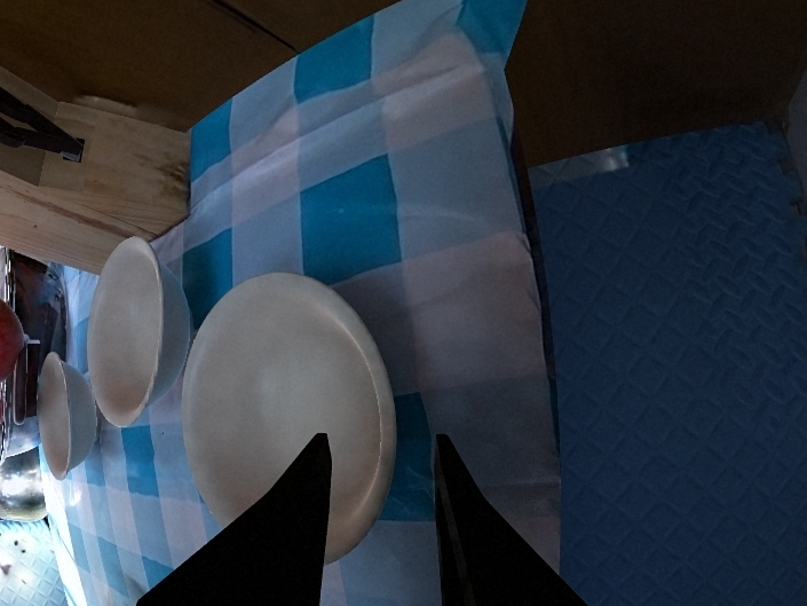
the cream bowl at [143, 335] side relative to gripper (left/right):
left
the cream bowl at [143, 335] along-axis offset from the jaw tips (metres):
0.13
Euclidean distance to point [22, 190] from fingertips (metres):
0.26
